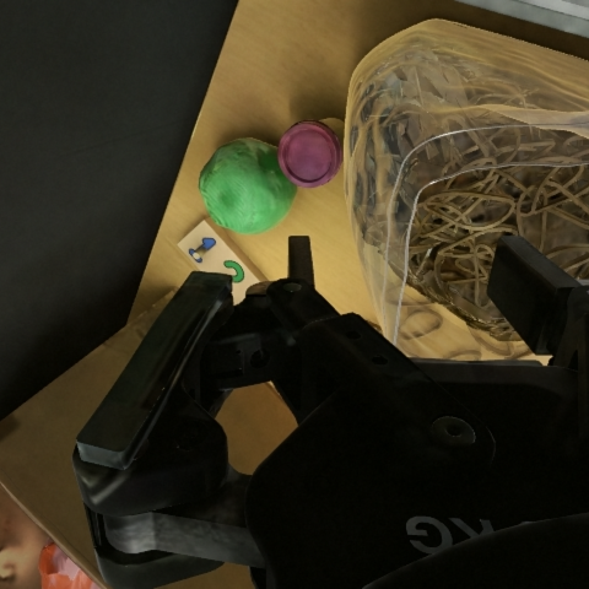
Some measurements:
The in-plane displacement between the gripper axis and the spot at 57,32 amounts to 7.3 in to the left and 2.6 in up.
Looking through the camera, the green ball is about 14.9 in away.
In the pointing direction, the distance still to close between the jaws and the spot at 57,32 is 7.1 in.
Distance from the claw tips to the spot at 461,211 is estimated at 4.0 in.
